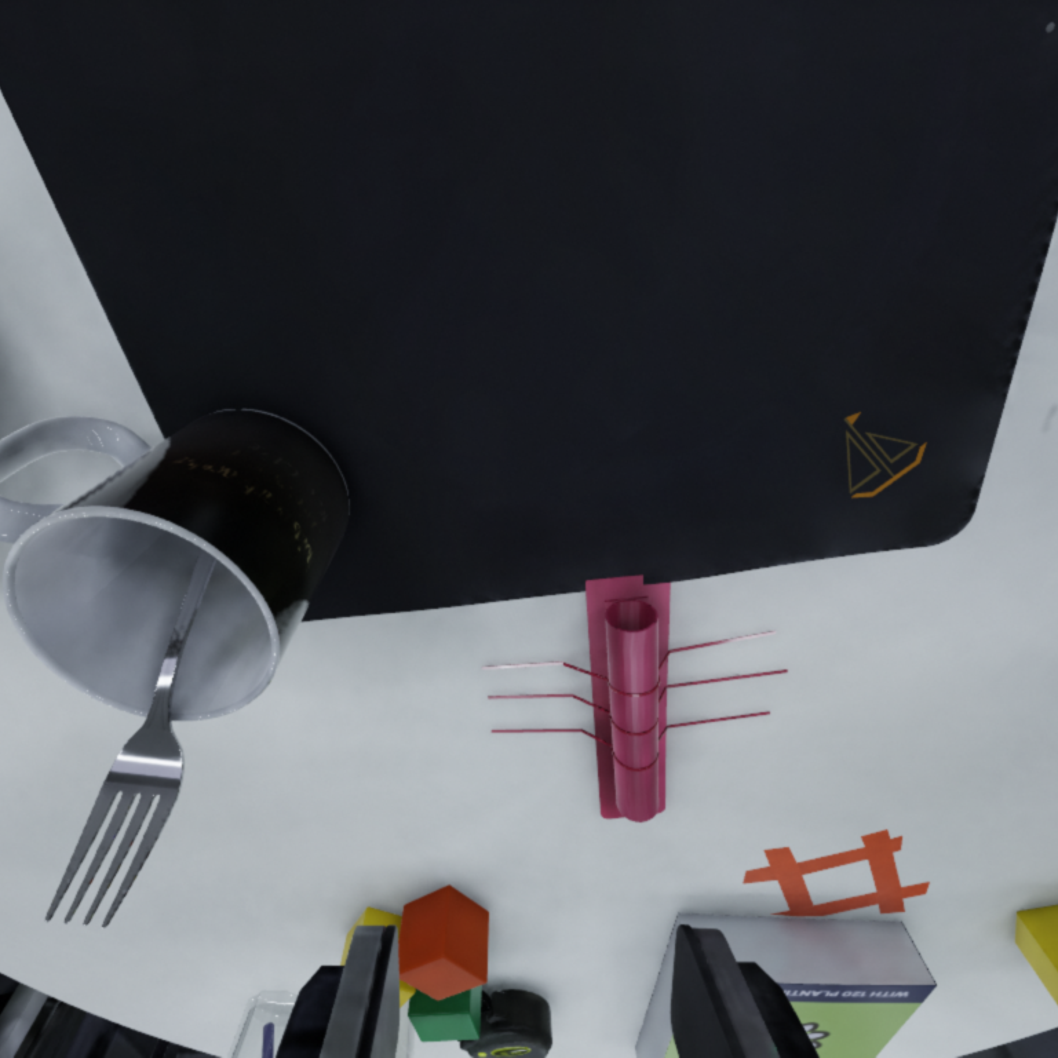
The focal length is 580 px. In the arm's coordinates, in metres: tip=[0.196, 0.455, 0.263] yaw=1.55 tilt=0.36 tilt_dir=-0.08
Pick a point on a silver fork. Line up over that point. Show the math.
Silver fork: at (160, 759)
Where the gripper would land: (518, 477)
Error right in the image ~ -0.128 m
Error up in the image ~ -0.059 m
Image right, in the arm's axes = (cos(yaw), sin(yaw)) = (cos(1.55), sin(1.55)) = (0.021, 1.000)
Image up, in the arm's axes = (-sin(yaw), cos(yaw)) = (-1.000, 0.021)
Move = error right * image right + error up * image up = -0.128 * (0.021, 1.000) + (-0.059) * (-1.000, 0.021) = (0.056, -0.129) m
Goal = tip + move = (0.196, 0.455) + (0.056, -0.129) = (0.252, 0.326) m
Distance to move = sqrt(0.056**2 + (-0.129)**2) = 0.141 m
Lined up already (within 0.02 m)? 0.141 >= 0.02, so no
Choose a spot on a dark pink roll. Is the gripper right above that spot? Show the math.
Dark pink roll: at (620, 617)
Where the gripper would land: (518, 477)
Error right in the image ~ 0.056 m
Error up in the image ~ -0.080 m
Image right, in the arm's axes = (cos(yaw), sin(yaw)) = (cos(1.55), sin(1.55)) = (0.021, 1.000)
Image up, in the arm's axes = (-sin(yaw), cos(yaw)) = (-1.000, 0.021)
Move = error right * image right + error up * image up = 0.056 * (0.021, 1.000) + (-0.080) * (-1.000, 0.021) = (0.081, 0.054) m
Goal = tip + move = (0.196, 0.455) + (0.081, 0.054) = (0.277, 0.509) m
Distance to move = sqrt(0.081**2 + 0.054**2) = 0.097 m
Lined up (within 0.02 m)? 0.097 >= 0.02, so no
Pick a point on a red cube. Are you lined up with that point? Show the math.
Red cube: at (447, 963)
Where the gripper would land: (518, 477)
Error right in the image ~ -0.044 m
Error up in the image ~ -0.353 m
Image right, in the arm's axes = (cos(yaw), sin(yaw)) = (cos(1.55), sin(1.55)) = (0.021, 1.000)
Image up, in the arm's axes = (-sin(yaw), cos(yaw)) = (-1.000, 0.021)
Move = error right * image right + error up * image up = -0.044 * (0.021, 1.000) + (-0.353) * (-1.000, 0.021) = (0.352, -0.051) m
Goal = tip + move = (0.196, 0.455) + (0.352, -0.051) = (0.548, 0.404) m
Distance to move = sqrt(0.352**2 + (-0.051)**2) = 0.356 m
Lined up (within 0.02 m)? 0.356 >= 0.02, so no
